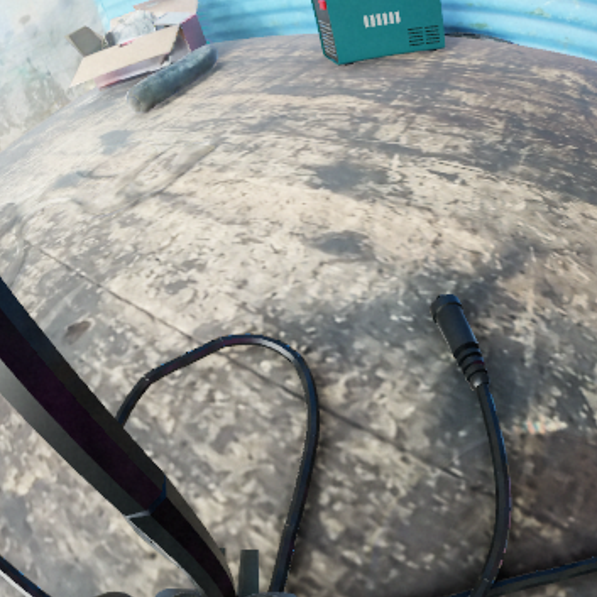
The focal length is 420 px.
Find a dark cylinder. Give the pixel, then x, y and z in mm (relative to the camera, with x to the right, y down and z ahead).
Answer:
(153, 93), at (-278, -411, 741)

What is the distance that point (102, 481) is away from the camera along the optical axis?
0.040 meters

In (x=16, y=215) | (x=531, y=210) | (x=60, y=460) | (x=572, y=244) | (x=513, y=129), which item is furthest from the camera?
(x=16, y=215)

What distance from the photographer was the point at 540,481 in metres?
0.192

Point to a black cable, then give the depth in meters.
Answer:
[2, 327], 0.032 meters

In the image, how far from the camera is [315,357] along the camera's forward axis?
279 mm

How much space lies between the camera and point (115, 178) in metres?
0.560

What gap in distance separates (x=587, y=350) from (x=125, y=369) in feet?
1.094

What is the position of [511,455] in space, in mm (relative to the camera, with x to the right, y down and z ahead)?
(121, 85, 206)

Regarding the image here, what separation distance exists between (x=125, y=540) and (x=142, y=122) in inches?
28.76

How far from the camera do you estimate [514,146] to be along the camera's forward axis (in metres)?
0.423

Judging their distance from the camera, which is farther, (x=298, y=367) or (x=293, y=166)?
(x=293, y=166)

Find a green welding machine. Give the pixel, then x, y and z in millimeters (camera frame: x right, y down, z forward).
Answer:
(377,32), at (155, -487, 669)

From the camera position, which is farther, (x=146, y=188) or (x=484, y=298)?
(x=146, y=188)

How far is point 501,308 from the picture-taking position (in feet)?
0.908

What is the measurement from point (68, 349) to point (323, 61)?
2.360ft

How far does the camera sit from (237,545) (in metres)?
0.200

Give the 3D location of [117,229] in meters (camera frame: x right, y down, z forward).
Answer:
(-0.206, -0.082, 0.453)

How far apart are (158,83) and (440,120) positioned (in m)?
0.566

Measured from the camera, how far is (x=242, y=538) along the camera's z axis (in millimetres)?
202
